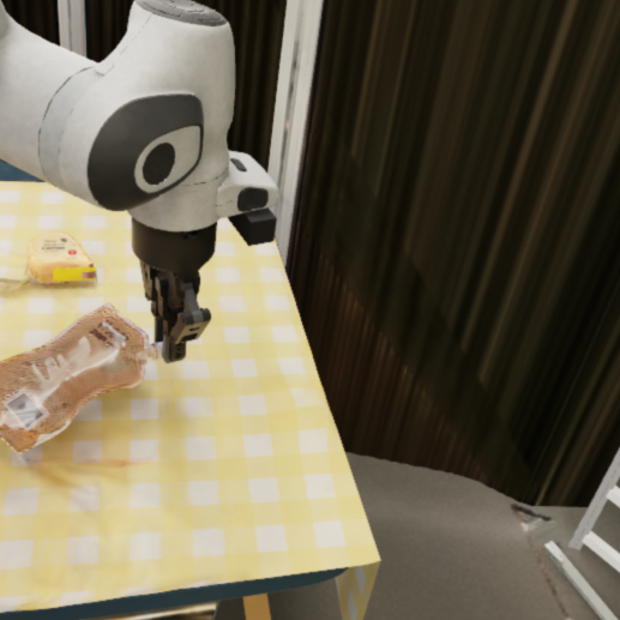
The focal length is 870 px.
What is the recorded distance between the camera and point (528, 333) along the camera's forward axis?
142.2 cm

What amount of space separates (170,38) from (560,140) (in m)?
0.735

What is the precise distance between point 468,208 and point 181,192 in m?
0.683

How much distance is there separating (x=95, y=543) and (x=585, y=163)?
0.850 metres

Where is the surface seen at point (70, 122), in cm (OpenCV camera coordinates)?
(-16.3, -12.7, 59.7)

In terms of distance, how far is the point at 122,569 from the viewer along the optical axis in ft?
2.407

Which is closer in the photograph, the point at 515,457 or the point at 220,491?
the point at 220,491

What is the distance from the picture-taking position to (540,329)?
55.67 inches

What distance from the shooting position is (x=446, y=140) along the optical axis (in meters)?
1.236

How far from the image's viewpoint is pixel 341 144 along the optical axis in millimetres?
1265

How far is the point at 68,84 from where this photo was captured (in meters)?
0.608

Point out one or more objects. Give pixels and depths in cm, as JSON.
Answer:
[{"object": "brown packet", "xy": [86, 357], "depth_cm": 84.7}, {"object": "orange tape measure", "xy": [58, 250], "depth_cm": 100.6}]

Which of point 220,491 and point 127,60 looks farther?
point 220,491

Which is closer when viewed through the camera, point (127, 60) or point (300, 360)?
point (127, 60)

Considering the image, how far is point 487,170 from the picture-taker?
1253 millimetres

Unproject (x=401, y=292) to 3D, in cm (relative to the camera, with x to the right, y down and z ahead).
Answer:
(14.9, -2.9, 141.0)

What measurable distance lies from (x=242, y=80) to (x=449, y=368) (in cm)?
59.1

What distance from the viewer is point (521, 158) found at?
4.053ft
